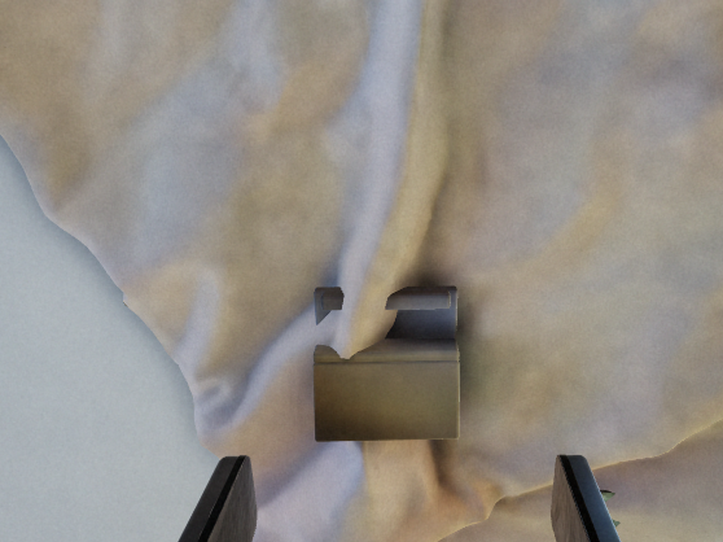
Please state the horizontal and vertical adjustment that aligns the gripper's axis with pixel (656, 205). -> 7.2 centimeters right / 5.5 centimeters up
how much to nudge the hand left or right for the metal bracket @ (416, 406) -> 0.3 centimeters right
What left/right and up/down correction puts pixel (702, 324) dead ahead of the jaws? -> 9.0 centimeters right / 1.9 centimeters up
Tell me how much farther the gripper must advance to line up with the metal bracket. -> approximately 2.8 centimeters
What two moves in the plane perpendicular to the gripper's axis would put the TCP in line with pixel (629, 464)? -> 7.6 centimeters right / 3.6 centimeters down
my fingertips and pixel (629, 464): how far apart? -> approximately 9.6 centimeters
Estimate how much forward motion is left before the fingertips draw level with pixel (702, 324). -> approximately 4.2 centimeters
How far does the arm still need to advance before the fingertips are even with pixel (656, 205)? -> approximately 4.6 centimeters
